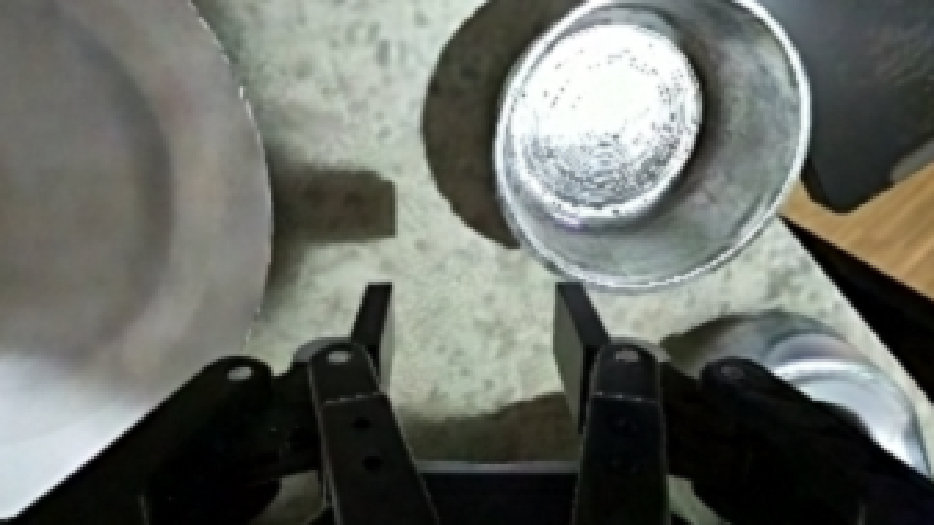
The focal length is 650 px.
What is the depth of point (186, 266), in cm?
23.6
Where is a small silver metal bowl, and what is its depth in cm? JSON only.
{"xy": [617, 161], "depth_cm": 26.3}
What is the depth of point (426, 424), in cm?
28.9
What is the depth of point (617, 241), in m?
0.262
